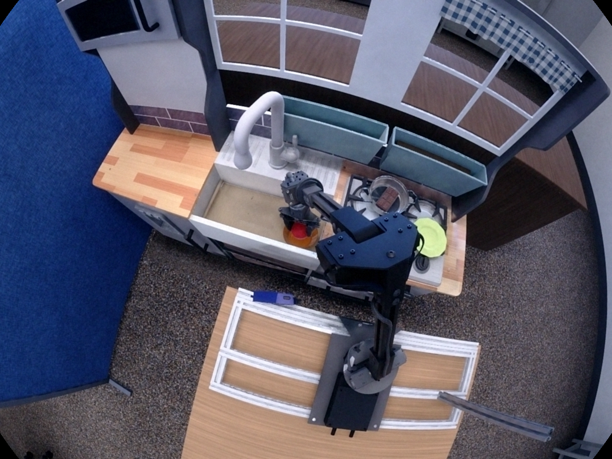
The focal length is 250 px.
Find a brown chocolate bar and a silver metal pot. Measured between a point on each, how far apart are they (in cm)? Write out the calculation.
Brown chocolate bar: at (387, 200), depth ≈ 56.3 cm
Silver metal pot: at (378, 184), depth ≈ 59.0 cm
Difference across the image ≈ 4.4 cm
Depth difference = 59.0 - 56.3 = 2.7 cm
Straight-line distance = √(difference across the image² + depth difference²) = √(4.4² + 2.7²) = 5.2 cm
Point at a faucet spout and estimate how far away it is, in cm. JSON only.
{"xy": [275, 99], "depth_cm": 39.8}
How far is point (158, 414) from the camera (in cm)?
79.7
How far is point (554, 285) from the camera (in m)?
1.136
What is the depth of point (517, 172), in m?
0.602
